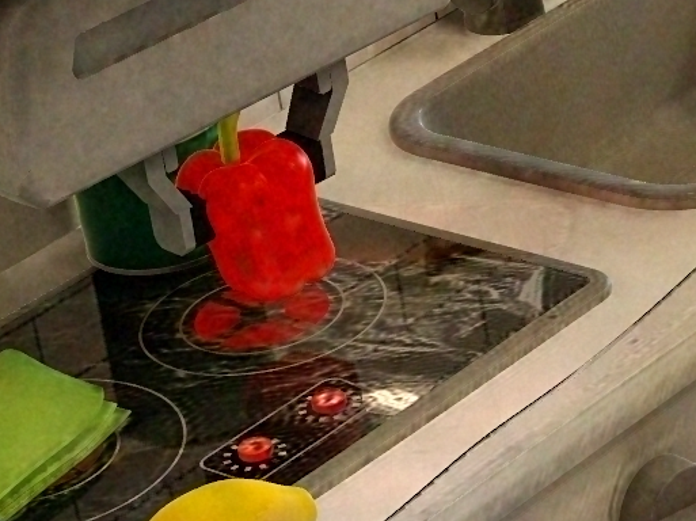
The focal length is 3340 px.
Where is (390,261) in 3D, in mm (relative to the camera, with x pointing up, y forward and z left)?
(0, 1239, -16)

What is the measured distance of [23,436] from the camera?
1132mm

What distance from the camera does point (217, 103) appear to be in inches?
44.92

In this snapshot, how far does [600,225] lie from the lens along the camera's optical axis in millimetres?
1246

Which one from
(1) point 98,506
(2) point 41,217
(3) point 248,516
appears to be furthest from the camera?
(2) point 41,217

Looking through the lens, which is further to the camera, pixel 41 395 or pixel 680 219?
pixel 680 219

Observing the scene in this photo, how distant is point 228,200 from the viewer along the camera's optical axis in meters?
1.159

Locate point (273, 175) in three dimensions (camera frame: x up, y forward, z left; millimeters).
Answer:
(30, 1166, 26)

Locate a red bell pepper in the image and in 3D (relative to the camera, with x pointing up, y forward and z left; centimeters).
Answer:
(263, 247), at (0.5, 116.8, 2.9)

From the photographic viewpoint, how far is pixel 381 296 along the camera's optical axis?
121.4 cm

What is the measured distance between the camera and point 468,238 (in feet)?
4.083

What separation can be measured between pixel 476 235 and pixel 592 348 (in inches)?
4.25

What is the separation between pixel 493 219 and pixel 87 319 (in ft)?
0.521

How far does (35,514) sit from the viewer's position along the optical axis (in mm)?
1113

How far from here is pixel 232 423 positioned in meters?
1.147

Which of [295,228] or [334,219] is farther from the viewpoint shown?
[334,219]

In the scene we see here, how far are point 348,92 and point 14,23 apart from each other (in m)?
0.335

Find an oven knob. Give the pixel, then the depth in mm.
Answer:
(657,498), 1154 mm

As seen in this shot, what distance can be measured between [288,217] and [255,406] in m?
0.068
